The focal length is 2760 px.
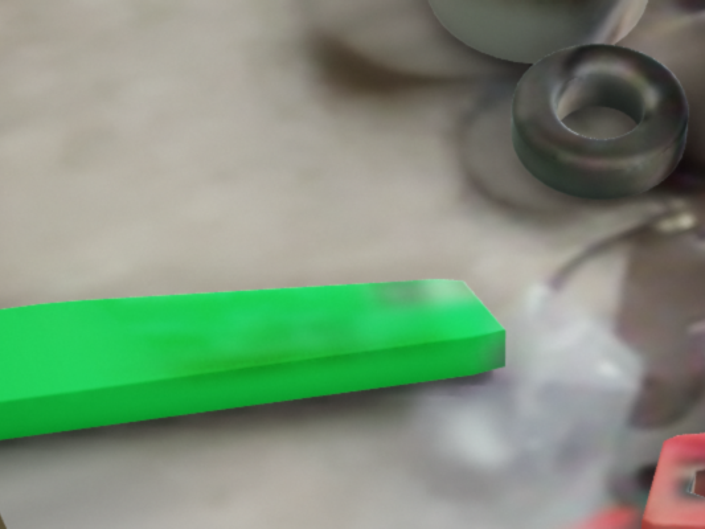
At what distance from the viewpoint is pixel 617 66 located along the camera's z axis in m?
0.53

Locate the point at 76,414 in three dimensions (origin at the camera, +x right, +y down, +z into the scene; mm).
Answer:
(-49, 26, 485)

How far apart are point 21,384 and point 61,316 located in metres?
0.02

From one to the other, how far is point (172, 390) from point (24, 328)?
0.03m

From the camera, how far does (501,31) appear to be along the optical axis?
53.8cm

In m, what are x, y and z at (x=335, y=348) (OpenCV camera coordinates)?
(-0.003, 0.015, 0.484)

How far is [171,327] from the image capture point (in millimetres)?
489

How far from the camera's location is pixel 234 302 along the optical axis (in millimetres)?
492

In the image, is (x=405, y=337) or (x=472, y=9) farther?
(x=472, y=9)

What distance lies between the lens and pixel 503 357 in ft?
1.61

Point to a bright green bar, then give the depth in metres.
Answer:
(332,333), 0.486 metres

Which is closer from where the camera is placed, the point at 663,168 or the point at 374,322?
the point at 374,322

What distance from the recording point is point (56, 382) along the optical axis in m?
0.48

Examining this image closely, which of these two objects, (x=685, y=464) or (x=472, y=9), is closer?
(x=685, y=464)

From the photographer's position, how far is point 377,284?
49.3cm

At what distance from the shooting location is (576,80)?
530mm

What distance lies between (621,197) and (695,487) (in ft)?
0.26
